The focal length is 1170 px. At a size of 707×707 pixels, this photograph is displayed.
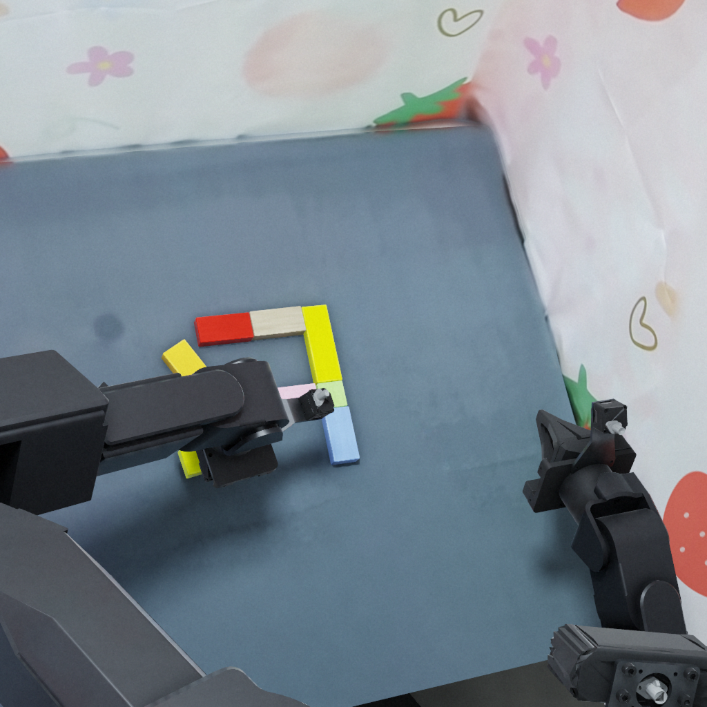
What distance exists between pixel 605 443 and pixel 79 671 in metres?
0.61

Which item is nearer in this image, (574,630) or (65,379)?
(574,630)

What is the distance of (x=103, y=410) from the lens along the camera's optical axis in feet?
2.87

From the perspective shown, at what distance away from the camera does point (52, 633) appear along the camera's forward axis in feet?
2.24

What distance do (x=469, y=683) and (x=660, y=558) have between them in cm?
102.1

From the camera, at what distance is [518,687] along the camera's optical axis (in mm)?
2047

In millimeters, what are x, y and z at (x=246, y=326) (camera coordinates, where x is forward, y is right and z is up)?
(1307, -119, 30)

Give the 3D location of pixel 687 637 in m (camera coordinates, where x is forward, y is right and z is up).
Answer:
(0.665, 0.190, -0.162)

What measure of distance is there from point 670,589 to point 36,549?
1.951 ft

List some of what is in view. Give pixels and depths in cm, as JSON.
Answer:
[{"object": "plain wood coloured block", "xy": [269, 322], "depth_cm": 131.6}, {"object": "red rectangular block", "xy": [229, 333], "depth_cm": 129.8}, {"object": "long yellow block", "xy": [324, 369], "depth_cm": 131.6}, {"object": "blue block", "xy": [341, 425], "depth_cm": 129.8}]

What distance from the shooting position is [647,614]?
1.05 m

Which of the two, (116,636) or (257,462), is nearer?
(116,636)

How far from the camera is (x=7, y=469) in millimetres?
847

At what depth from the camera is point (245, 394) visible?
1.02m

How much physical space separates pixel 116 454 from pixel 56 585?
0.683 ft

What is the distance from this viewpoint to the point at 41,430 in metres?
0.84

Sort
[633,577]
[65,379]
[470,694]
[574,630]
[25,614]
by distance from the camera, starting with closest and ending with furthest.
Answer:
[574,630] → [25,614] → [65,379] → [633,577] → [470,694]

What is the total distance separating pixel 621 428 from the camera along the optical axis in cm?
108.1
